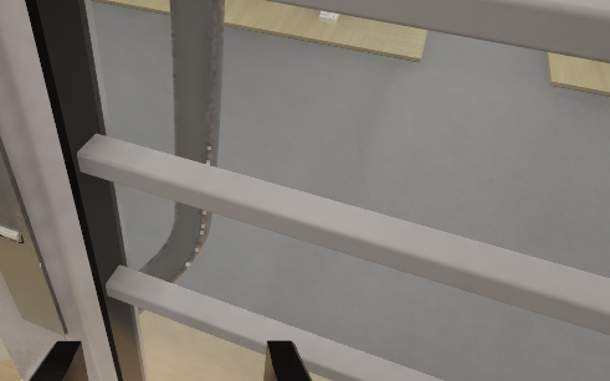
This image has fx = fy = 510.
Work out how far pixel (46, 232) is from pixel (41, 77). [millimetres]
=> 73 mm
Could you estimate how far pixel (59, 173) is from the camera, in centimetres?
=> 16 cm
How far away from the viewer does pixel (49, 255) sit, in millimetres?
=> 190 mm
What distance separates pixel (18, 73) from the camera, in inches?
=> 5 in
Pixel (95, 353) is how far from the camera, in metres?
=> 0.23 m
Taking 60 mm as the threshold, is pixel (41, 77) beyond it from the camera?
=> yes
